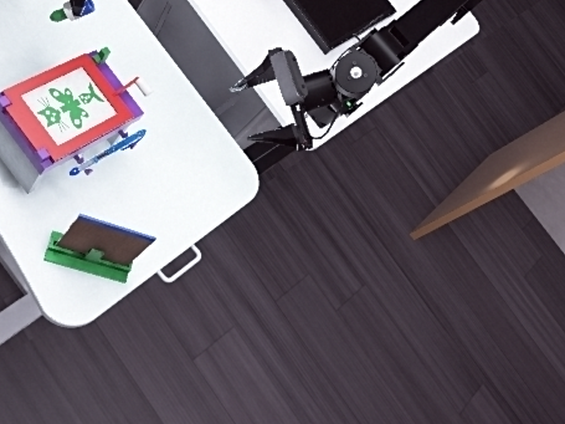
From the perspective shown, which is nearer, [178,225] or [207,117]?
[178,225]

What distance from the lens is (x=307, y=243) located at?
2.200m

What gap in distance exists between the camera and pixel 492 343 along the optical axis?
7.966 feet

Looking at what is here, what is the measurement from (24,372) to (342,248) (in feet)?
3.267

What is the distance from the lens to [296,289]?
6.962 ft

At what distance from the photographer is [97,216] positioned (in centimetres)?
117.9

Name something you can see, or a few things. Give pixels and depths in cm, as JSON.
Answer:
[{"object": "craft station", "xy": [11, 141], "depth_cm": 107.4}, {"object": "picture board", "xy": [134, 243], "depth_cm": 107.2}, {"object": "easel", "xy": [67, 258], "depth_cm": 112.3}]

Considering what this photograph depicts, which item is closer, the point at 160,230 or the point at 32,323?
the point at 160,230

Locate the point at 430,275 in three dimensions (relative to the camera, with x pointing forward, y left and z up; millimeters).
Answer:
(2401, -484, -202)

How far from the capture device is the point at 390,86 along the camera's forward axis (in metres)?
1.523

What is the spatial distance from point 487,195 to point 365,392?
66.5 centimetres

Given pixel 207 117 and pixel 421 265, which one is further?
pixel 421 265

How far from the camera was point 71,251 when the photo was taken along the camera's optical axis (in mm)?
1116

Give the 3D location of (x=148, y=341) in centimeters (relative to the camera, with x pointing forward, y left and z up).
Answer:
(184.8, 33.5, -31.8)

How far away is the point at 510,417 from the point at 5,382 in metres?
1.527

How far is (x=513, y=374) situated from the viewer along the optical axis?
2424mm

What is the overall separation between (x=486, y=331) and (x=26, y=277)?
1730 millimetres

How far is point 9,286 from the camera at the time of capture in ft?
5.654
